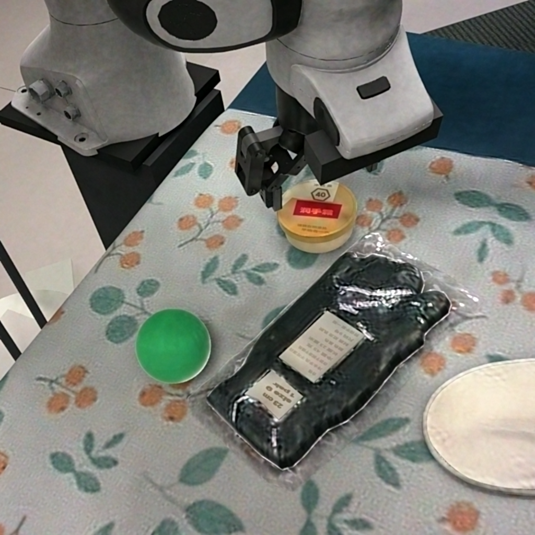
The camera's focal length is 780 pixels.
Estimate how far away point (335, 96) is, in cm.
48.9
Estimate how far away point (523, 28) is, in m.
1.39
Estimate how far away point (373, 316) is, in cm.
65.5
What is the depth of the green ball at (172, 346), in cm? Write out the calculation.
Real span ≈ 6.1 cm
Endpoints: (172, 308), (172, 383)
Span in pixels = 383 - 308 = 75 px
Distance = focal length · real span / span in pixels = 780 · 6.1 / 75 = 63.4 cm
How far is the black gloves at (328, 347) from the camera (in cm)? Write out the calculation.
Real span ≈ 12.1 cm
Endpoints: (289, 304), (384, 407)
Span in pixels = √((384 - 289)² + (407 - 304)²) = 140 px
Distance = focal length · real span / span in pixels = 780 · 12.1 / 140 = 67.4 cm
